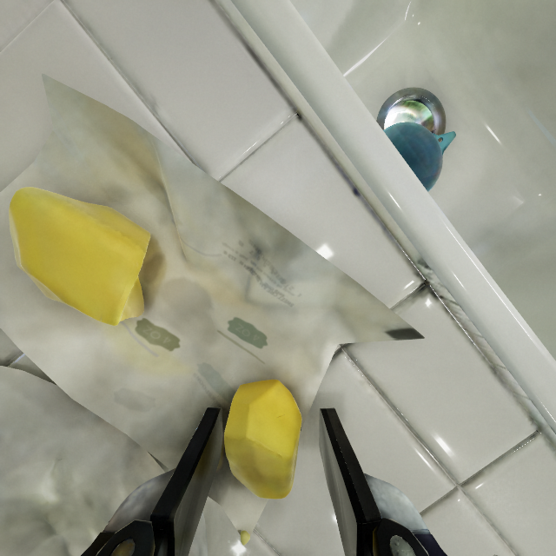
Query: Would a move to the left bring the gripper in line with pixel (297, 140)?
(a) No
(b) Yes
Result: a
Query: distance left right from fingers to pixel (133, 69)?
(a) left: 66 mm
(b) right: 66 mm
Result: a
Query: the depth at pixel (297, 140)?
(a) 84 mm
(b) 8 mm
(c) 18 mm
(d) 39 mm
Result: a
Query: I'm trying to aim at pixel (7, 142) — tell me the sideways and up/down shift.
(a) right: 129 mm, up: 138 mm
(b) left: 129 mm, down: 138 mm
(c) left: 129 mm, up: 138 mm
(d) right: 129 mm, down: 138 mm
Result: c
Query: Vertically, in the gripper's view, how far is pixel (133, 69) from the jaws' center line?
(a) up: 171 mm
(b) down: 171 mm
Result: a
Query: how far in front of the tool tip is pixel (133, 69), along the approach
I need it in mm.
Result: 7 mm
